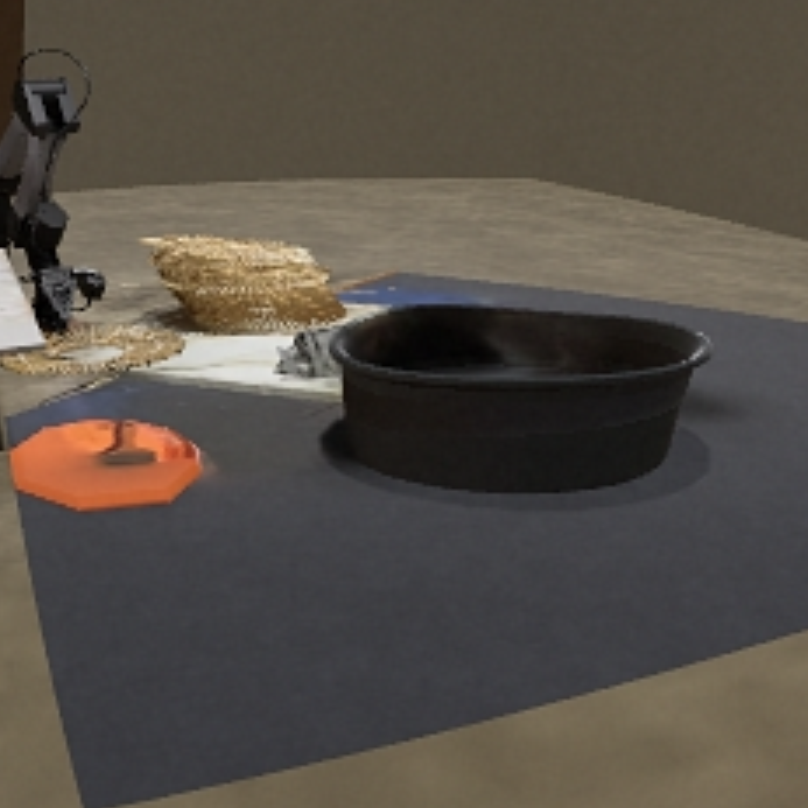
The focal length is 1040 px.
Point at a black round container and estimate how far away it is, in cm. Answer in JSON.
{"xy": [575, 417], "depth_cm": 114.6}
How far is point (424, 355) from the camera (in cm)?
148.0
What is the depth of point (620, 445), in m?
1.199
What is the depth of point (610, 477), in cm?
121.4
